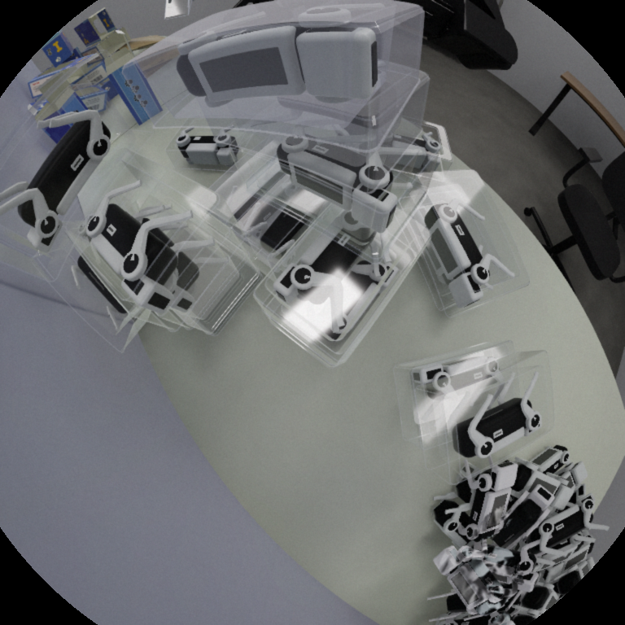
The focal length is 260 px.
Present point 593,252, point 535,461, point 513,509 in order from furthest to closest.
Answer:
point 593,252 > point 535,461 > point 513,509

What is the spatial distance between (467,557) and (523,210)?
183.8cm

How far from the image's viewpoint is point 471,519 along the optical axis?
0.718ft

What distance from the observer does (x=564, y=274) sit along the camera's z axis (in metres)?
1.017

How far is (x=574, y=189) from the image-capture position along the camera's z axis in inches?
28.01

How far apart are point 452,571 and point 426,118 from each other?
2129 mm

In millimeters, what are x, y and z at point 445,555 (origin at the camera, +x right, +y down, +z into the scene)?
(162, 296, 189)

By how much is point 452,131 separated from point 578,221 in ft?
3.595

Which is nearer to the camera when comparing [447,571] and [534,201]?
[447,571]

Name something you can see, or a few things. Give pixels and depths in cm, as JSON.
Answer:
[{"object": "toy", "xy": [458, 423], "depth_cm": 20.0}]

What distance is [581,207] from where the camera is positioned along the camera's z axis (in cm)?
69.1

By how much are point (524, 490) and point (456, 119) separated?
2185mm

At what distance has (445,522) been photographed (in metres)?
0.237

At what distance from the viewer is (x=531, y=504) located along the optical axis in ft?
0.577

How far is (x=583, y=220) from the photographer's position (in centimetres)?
67.6

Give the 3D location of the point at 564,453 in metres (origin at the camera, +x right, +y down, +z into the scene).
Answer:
(0.414, 0.232, 0.239)

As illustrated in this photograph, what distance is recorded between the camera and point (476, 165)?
126.6 cm

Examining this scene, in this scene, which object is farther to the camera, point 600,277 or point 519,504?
point 600,277
